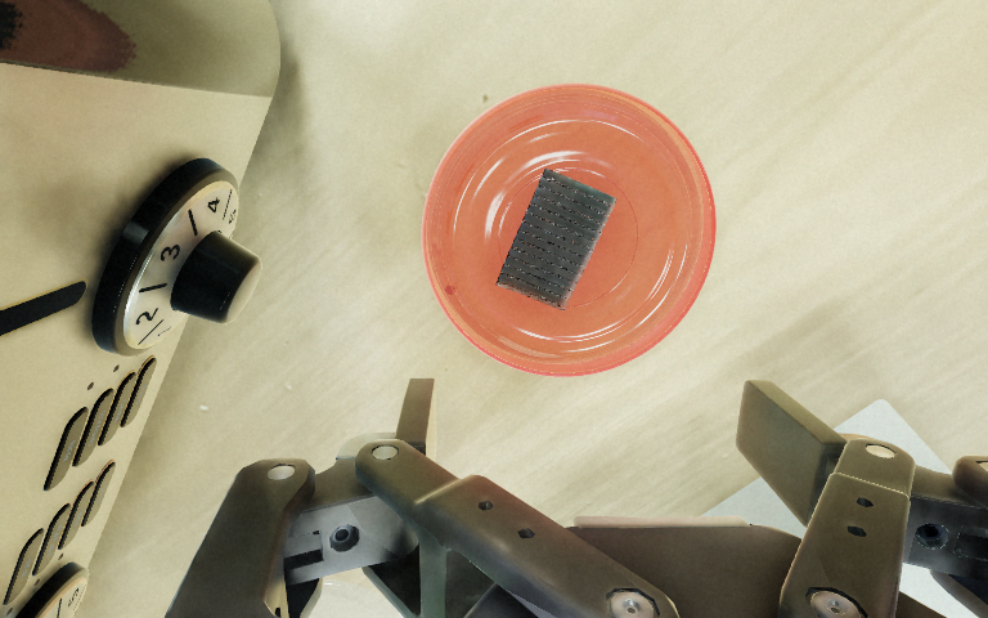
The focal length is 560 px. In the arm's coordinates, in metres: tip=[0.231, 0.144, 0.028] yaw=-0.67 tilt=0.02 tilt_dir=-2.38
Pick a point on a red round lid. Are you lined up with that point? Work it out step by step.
Red round lid: at (605, 262)
Spot straight below the gripper: (573, 371)
Offset right in the image ≈ 0.009 m
Offset up in the image ≈ 0.035 m
Image right, in the arm's axes = (cos(yaw), sin(yaw)) = (cos(-0.67), sin(-0.67)) = (0.784, -0.621)
Image up, in the arm's axes = (-sin(yaw), cos(yaw)) = (0.621, 0.784)
Move = offset right × image right + offset up × image up = 0.009 × (0.784, -0.621) + 0.035 × (0.621, 0.784) = (0.029, 0.022) m
New position = tip + move = (0.231, 0.144) + (0.029, 0.022) = (0.260, 0.166) m
Length of the move = √(0.029² + 0.022²) = 0.036 m
Lined up (within 0.02 m)? 0.036 ≥ 0.02, so no
